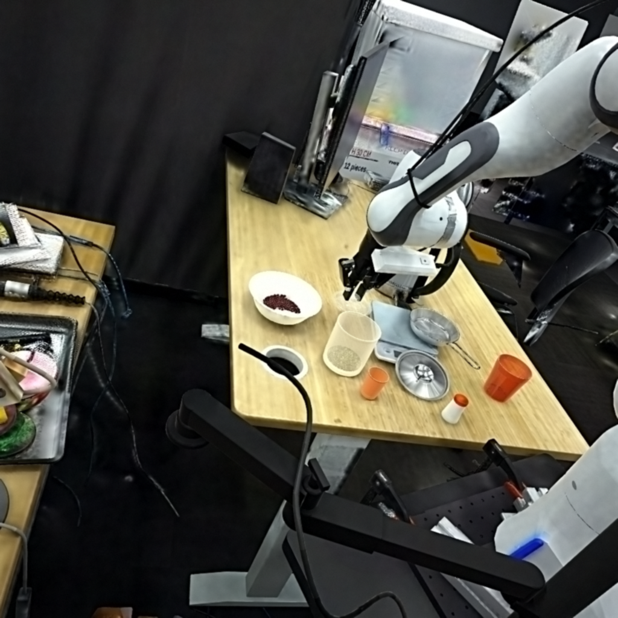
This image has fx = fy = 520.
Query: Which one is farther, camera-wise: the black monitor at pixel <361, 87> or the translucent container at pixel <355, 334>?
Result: the black monitor
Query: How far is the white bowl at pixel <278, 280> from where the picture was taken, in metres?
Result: about 1.15 m
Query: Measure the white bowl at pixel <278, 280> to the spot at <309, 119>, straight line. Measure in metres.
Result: about 0.97 m
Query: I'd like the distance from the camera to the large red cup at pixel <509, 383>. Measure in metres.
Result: about 1.07 m
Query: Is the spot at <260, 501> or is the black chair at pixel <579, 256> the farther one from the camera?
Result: the black chair at pixel <579, 256>
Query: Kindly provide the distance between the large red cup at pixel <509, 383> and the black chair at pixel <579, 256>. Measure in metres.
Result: about 1.12 m
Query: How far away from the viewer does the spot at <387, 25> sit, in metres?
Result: about 1.76 m
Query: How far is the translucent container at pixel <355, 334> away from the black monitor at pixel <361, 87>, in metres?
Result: about 0.69 m
